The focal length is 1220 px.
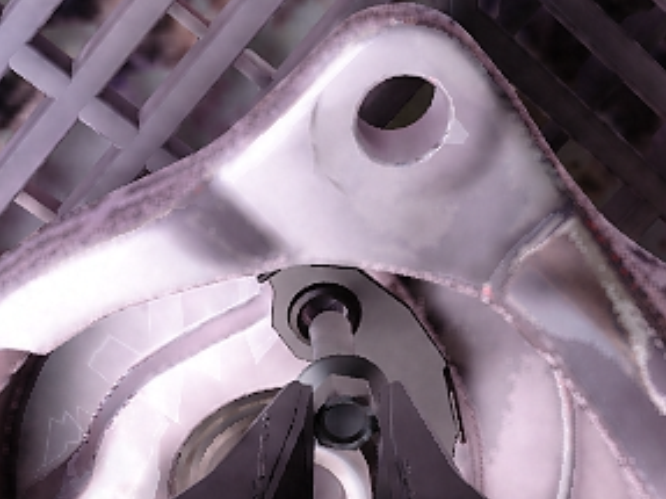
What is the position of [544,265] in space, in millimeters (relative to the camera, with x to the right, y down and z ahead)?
(26, 2, 152)

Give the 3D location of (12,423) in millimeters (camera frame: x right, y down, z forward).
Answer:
(-49, 27, 189)

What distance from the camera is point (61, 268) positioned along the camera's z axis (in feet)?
0.481

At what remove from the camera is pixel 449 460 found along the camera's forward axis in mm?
112

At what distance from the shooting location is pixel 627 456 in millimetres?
144

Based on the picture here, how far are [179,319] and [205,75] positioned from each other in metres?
0.039

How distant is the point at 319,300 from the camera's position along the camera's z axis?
0.184 metres

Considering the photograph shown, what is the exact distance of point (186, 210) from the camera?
0.146m

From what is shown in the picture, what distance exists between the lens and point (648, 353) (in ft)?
0.469

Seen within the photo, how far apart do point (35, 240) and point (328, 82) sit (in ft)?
0.140

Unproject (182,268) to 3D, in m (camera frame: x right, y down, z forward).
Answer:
(-0.018, 0.002, 0.148)

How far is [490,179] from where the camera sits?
151mm

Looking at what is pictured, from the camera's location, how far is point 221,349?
181 millimetres

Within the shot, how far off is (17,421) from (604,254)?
9.5cm

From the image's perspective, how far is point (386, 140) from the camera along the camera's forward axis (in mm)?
155
